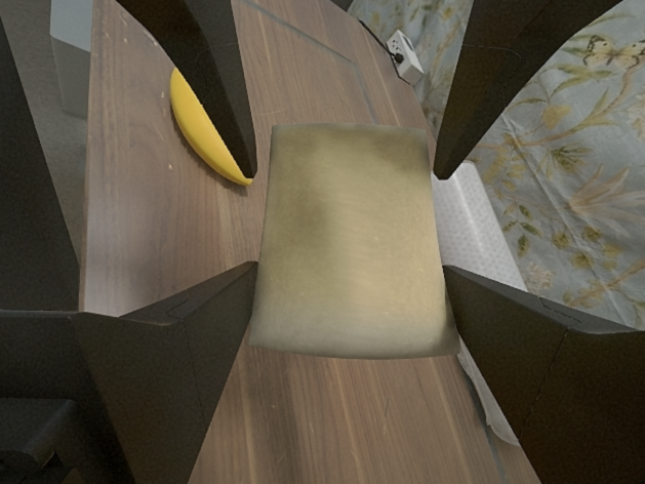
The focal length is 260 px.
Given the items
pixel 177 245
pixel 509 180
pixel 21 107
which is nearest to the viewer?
pixel 177 245

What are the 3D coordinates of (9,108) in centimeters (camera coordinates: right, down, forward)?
(-34.0, -14.6, 28.3)

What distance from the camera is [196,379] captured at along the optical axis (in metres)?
0.064

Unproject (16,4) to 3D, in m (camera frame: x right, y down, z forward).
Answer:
(-1.222, -0.949, 1.041)

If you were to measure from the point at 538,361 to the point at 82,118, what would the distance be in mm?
1486

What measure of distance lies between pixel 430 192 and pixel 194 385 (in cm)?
10.8

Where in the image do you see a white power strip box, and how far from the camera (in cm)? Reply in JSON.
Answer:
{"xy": [403, 70], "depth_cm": 74.5}

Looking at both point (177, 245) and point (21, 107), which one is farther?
point (21, 107)

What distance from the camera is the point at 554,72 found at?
499mm

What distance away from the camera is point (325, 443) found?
0.847ft

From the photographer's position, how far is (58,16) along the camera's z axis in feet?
2.648

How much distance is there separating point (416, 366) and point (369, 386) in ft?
0.318

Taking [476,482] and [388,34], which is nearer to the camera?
[476,482]

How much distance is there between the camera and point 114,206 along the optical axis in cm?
22.5

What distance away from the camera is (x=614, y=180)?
0.459 m

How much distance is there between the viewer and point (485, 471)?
1.240 ft

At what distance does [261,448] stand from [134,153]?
0.957ft

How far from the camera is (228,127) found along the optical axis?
0.104 meters
